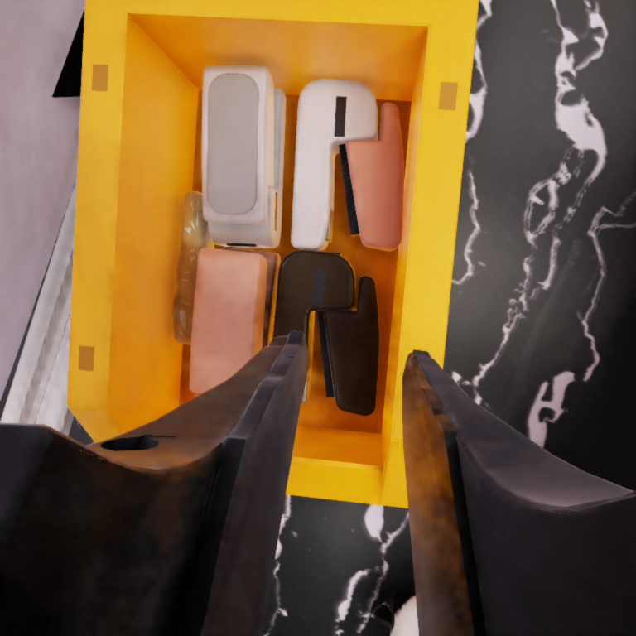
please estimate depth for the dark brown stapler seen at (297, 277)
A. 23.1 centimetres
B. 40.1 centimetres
A
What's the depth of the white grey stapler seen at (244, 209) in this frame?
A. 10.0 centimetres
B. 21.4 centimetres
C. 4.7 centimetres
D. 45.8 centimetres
B
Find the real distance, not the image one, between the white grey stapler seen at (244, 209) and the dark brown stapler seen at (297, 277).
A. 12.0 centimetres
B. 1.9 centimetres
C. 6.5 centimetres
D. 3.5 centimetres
D
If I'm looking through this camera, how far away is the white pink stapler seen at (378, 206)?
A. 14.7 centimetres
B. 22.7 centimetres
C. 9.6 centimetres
B
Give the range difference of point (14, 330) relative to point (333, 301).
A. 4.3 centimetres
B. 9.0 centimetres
B
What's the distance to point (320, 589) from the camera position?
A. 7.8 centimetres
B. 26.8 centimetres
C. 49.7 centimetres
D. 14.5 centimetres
B
